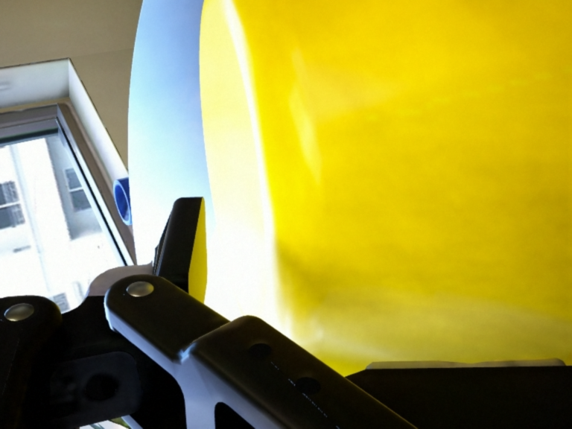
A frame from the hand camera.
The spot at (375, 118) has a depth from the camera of 138 mm.
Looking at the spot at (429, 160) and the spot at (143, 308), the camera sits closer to the spot at (143, 308).
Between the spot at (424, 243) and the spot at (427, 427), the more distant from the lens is the spot at (424, 243).
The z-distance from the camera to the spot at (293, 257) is 150 mm.
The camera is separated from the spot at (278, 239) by 152 mm.
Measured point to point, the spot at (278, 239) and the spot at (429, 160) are 39 mm apart.
